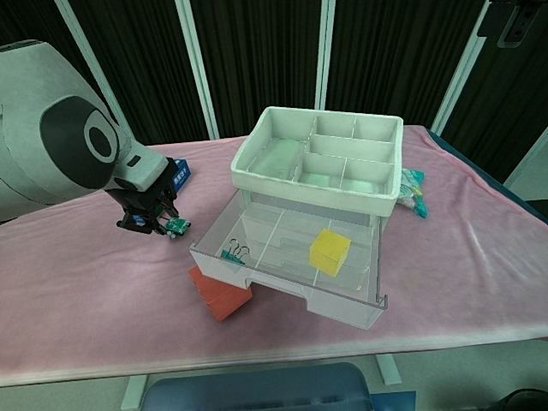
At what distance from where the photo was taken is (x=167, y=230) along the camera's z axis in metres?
0.491

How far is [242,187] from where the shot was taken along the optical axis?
0.325 meters

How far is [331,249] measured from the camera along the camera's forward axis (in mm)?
262

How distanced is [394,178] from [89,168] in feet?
1.076

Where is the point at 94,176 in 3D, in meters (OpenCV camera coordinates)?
(-0.186, -0.030, 0.237)

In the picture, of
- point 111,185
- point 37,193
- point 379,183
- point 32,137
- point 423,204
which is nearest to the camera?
point 32,137

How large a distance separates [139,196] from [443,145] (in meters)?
0.880

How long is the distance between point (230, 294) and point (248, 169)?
191mm

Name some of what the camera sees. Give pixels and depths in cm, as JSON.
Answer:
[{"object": "yellow cube", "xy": [324, 251], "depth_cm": 26.1}, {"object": "white drawer organizer", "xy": [359, 154], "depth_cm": 33.6}]

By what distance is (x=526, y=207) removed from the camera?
52.5 centimetres

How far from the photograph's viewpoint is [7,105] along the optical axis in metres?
0.204

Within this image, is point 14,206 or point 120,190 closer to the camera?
point 14,206

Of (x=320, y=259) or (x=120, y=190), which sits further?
(x=120, y=190)

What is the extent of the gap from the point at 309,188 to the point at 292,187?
0.072 ft

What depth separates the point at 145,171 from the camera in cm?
32.6

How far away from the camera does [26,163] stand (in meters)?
0.200

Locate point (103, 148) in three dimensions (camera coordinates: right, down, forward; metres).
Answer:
(-0.186, -0.062, 0.248)

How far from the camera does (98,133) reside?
0.247 meters
